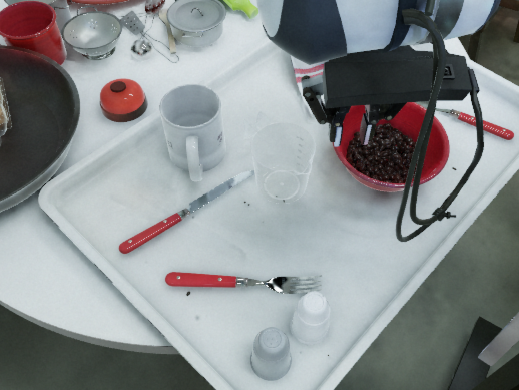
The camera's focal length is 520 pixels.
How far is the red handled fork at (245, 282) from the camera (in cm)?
63.0
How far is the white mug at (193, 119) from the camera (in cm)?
71.1
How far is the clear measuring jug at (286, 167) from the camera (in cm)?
69.3
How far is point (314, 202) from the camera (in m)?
0.711
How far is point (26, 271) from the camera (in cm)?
64.2
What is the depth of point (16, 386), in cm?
125.2
